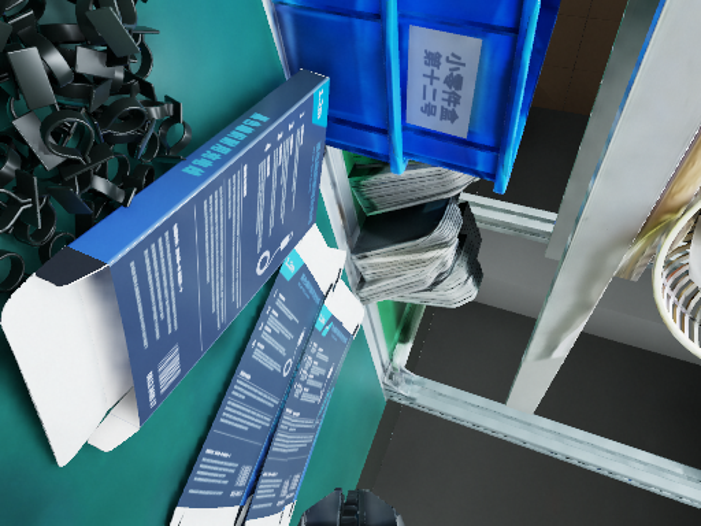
Tell me which of the grey flat cartons at x=368, y=295 and the open carton at x=159, y=247 sits nearer to the lens. Looks like the open carton.
Estimate the distance from the camera to the black ring clip at x=26, y=181. Answer in centimetres. That's 14.3 cm.
Now determine: the spot at x=245, y=85 or the spot at x=70, y=84, which is farther from the camera? The farther one is the spot at x=245, y=85.
Camera distance of the spot at x=451, y=230? Answer in centimetres. 41.8 cm, roughly.
So how far away from us is the spot at x=314, y=48 in this picture? Answer in centimetres. About 28.0 cm.
The spot at x=325, y=376 is it farther from camera than the spot at x=148, y=193? Return a boolean. True
